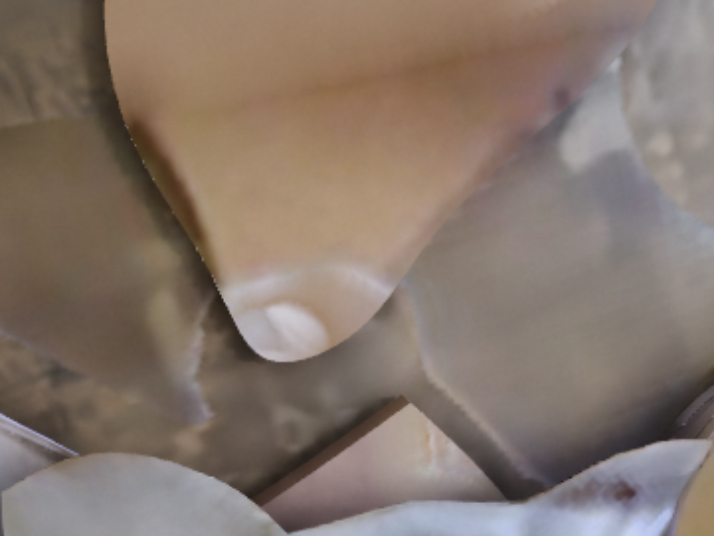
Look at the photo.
How far is point <558, 491> from me, looking through this camera, in cm?

about 19.2 cm

How far is point <434, 339> from me, looking through this camera, in cm?

about 19.8 cm

How far is point <404, 165> from me, looking through this camera, in cm?

about 18.4 cm

